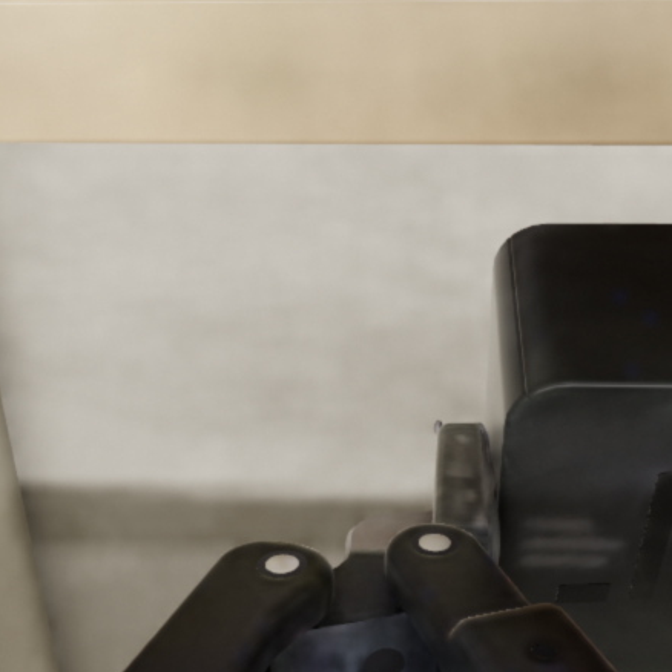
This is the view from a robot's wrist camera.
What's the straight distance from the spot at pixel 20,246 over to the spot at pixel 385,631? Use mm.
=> 201 mm
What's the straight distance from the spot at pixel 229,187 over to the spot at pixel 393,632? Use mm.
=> 174 mm
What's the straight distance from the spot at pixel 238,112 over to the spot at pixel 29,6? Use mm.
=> 29 mm
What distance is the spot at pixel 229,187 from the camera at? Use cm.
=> 27.1 cm
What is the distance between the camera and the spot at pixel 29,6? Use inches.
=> 5.3 in
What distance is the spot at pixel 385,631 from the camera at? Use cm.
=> 11.8 cm
